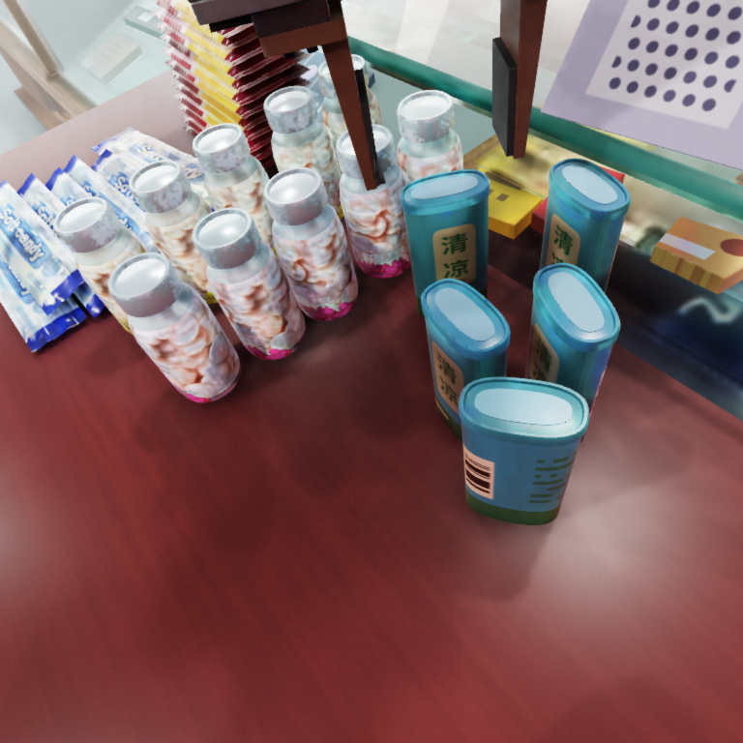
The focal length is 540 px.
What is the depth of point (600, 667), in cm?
19.4
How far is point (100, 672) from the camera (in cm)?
22.1
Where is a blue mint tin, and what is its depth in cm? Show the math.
Position in the image: (511, 438)
Edges: (462, 441), (574, 459)
Apparent size = √((574 - 462)² + (459 - 441)²) = 113 px
Real size ≈ 3.7 cm
Depth = focal length × real size / apparent size = 540 × 3.7 / 113 = 17.7 cm
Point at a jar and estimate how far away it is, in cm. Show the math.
Position in the image: (254, 305)
Edges: (228, 319), (292, 290)
Apparent size = √((292 - 228)² + (319 - 290)²) = 70 px
Real size ≈ 3.6 cm
Depth = focal length × real size / apparent size = 540 × 3.6 / 70 = 27.8 cm
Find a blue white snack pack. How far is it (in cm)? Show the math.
Position in the image: (42, 246)
Edges: (6, 262), (51, 228)
Apparent size = √((51 - 6)² + (262 - 228)²) = 56 px
Real size ≈ 3.9 cm
Depth = focal length × real size / apparent size = 540 × 3.9 / 56 = 37.6 cm
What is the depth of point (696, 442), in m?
0.235
